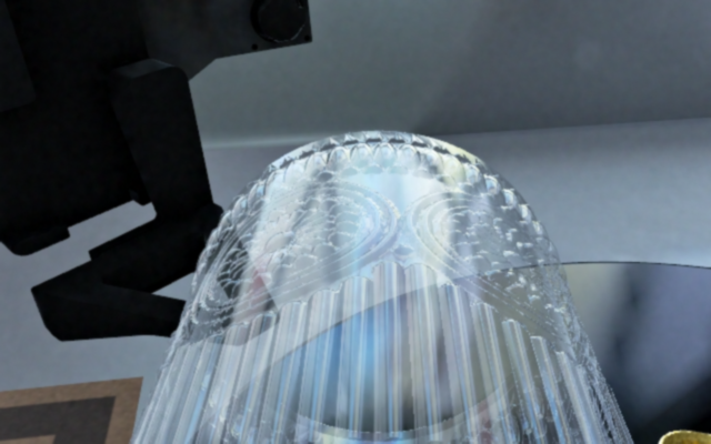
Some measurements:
1. Does the camera see point (189,54) from a shorter distance than point (71,27)?
No
2. For this image, determine the depth of point (204,201). Roughly is fine. Write numbers in words.
Twenty-five centimetres
3. Estimate how far from the lens point (132,152) is. Roughly is fine. Write numbers in words.
Twenty-four centimetres
4. Identify whichever of point (290,40) and point (60,72) lies farther from the camera.
Point (290,40)
5. How much is the distance from point (71,27) to point (132,152)? Roughly is fine. Write numbers in words.
Four centimetres
6. How much is the distance from point (189,54) to point (204,201)? Roughly is fine. Write numbers in words.
Six centimetres
7. Along the viewing direction, how far away is point (88,144)? Roughly is fine. Write numbers in words.
Twenty-three centimetres
8. what's the real distance point (60,72) to point (290,40)
Roughly is fine. Write numbers in words.
Nine centimetres
